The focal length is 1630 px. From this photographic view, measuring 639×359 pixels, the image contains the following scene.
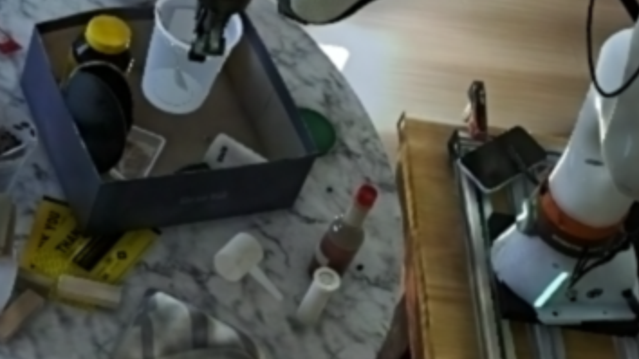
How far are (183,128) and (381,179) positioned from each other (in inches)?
11.44

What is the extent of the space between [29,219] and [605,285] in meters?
0.771

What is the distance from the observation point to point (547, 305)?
221.7 centimetres

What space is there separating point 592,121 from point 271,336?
0.491 m

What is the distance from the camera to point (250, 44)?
2272mm

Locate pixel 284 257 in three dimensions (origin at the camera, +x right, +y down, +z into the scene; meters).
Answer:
(-0.046, 0.102, 2.168)

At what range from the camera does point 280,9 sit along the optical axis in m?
1.949

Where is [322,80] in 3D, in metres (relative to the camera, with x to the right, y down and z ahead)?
(0.004, -0.146, 2.405)

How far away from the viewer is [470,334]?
222.3 cm

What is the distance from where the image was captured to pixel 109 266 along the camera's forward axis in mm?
2065

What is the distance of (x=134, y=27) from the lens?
2.233m

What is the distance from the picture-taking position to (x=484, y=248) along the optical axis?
7.537 feet

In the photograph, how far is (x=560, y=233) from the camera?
213.2cm

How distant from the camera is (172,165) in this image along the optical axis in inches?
86.78

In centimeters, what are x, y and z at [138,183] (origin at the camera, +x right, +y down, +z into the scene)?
(-22.3, 0.4, 202.6)

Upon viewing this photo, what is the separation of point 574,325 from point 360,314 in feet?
1.016
